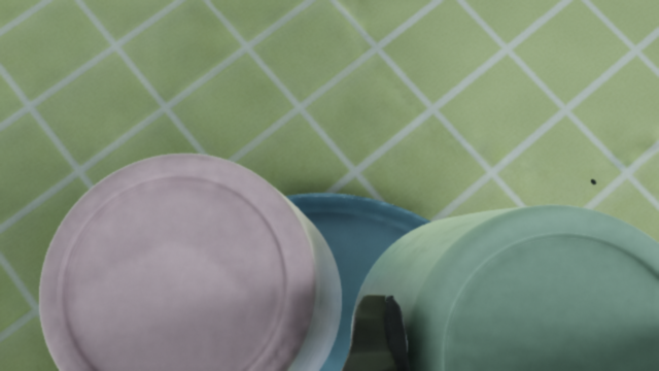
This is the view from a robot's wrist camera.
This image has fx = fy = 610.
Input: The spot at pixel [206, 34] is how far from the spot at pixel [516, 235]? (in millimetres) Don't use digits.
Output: two hundred fourteen millimetres
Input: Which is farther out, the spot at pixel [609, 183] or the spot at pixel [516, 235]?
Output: the spot at pixel [609, 183]
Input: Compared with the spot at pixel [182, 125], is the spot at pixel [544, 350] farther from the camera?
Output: no
